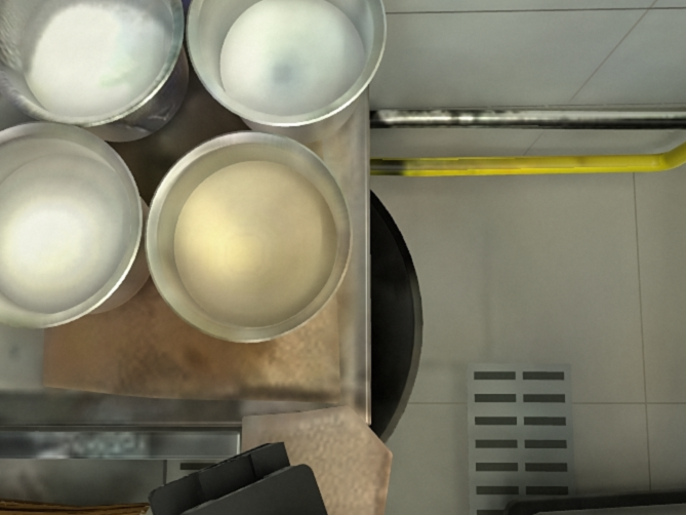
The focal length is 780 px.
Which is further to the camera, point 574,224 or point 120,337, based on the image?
point 574,224

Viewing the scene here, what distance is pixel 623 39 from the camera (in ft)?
2.75

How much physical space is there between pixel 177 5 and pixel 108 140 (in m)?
0.12

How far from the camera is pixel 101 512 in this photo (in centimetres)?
53.3

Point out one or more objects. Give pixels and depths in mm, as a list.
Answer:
- metal seasoning canister (64, 48): 520 mm

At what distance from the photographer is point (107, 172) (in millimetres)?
508

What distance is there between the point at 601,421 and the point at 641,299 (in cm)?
22.1

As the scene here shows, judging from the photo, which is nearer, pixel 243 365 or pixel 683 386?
pixel 243 365

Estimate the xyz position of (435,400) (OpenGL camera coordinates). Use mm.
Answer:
(157, -243, -1333)

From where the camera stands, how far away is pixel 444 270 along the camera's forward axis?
1360 millimetres

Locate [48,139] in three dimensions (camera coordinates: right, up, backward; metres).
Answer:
(-0.182, 0.073, -0.481)

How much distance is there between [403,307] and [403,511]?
1.452ft

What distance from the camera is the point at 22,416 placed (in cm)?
54.9

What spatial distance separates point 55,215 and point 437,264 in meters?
0.93

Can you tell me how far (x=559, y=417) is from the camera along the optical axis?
4.353 feet

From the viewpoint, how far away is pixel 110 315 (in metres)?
0.55

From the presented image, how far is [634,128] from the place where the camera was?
1.06 metres

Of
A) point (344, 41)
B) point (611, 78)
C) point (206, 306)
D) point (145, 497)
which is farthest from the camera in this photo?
point (611, 78)
